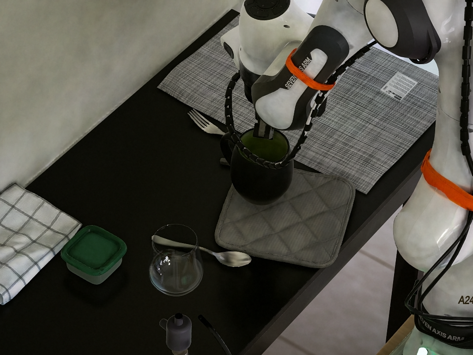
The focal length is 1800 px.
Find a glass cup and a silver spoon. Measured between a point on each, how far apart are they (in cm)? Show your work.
Glass cup: at (183, 263), depth ≈ 281.6 cm
Silver spoon: at (239, 259), depth ≈ 294.2 cm
Offset in the image plane ≈ 8.7 cm
Depth offset = 294.2 − 281.6 = 12.6 cm
Distance = √(offset in the image plane² + depth offset²) = √(8.7² + 12.6²) = 15.3 cm
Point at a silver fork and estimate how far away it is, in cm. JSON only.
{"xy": [208, 130], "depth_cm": 315.6}
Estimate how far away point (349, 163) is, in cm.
310.3
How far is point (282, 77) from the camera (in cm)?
259.9
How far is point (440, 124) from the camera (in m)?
2.394
